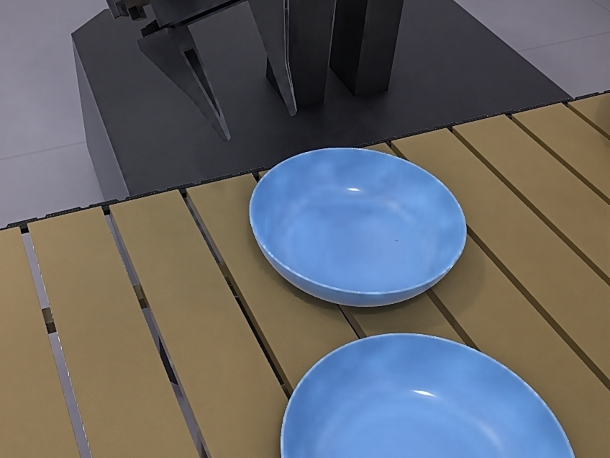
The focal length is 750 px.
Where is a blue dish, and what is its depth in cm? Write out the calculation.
Position in the image: (322, 204)
Edges: (249, 213), (465, 240)
Apparent size = √((465 − 249)² + (240 − 213)²) = 218 px
Real size ≈ 13.4 cm
Depth = focal length × real size ÷ apparent size = 750 × 13.4 ÷ 218 = 46.1 cm
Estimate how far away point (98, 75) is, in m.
1.01
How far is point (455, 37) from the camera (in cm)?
111.4
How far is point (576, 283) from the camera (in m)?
0.47
